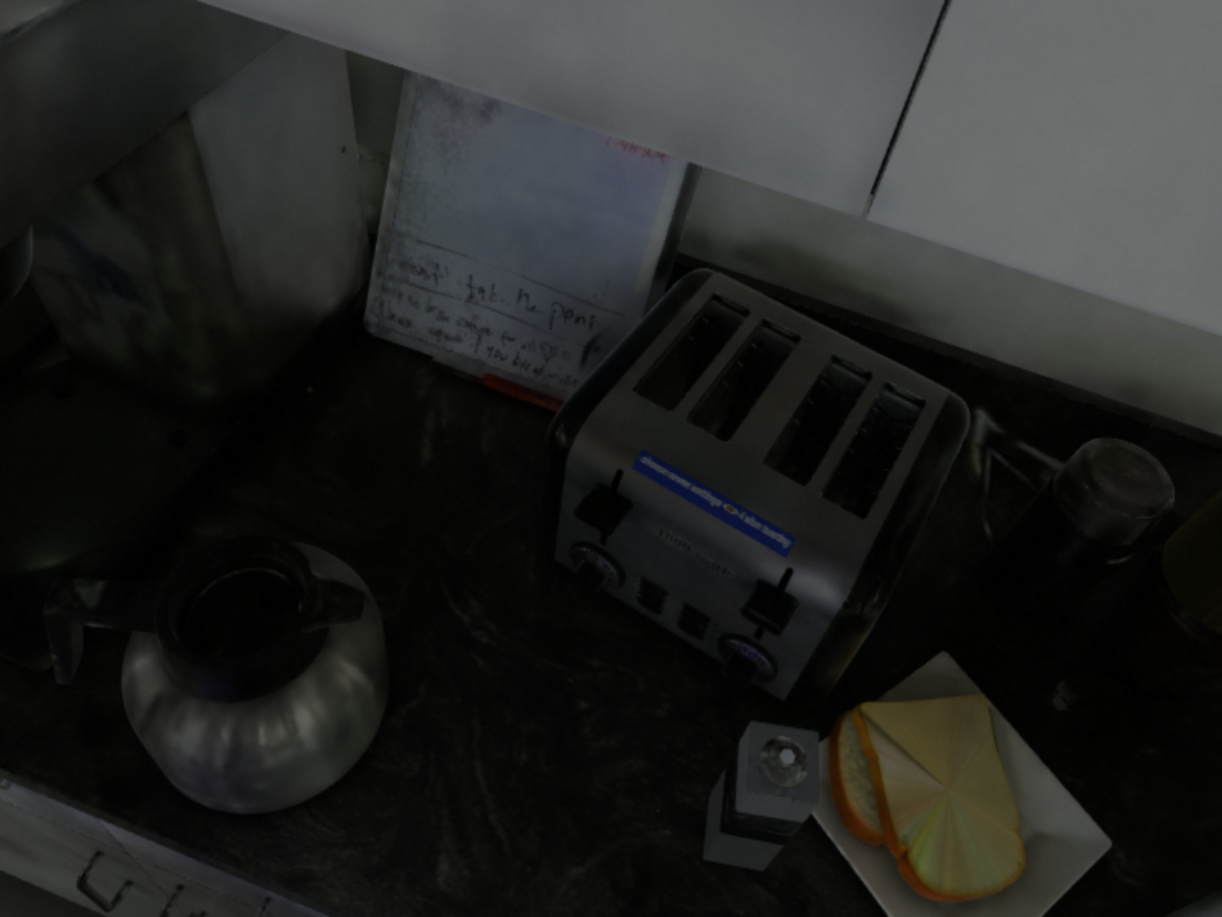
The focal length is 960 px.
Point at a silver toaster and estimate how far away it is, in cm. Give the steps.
Pixel: (699, 526)
Endpoints: (568, 398), (902, 568)
Apparent size = sqrt((902 - 568)**2 + (568 - 398)**2) = 375 px
Real size ~ 27.0 cm
Depth = focal length * real size / apparent size = 960 * 27.0 / 375 = 69.1 cm
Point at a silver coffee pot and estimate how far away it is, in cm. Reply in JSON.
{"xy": [227, 667], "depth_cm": 57.4}
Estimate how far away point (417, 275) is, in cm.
93.4
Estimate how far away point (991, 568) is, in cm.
89.2
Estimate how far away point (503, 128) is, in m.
0.862
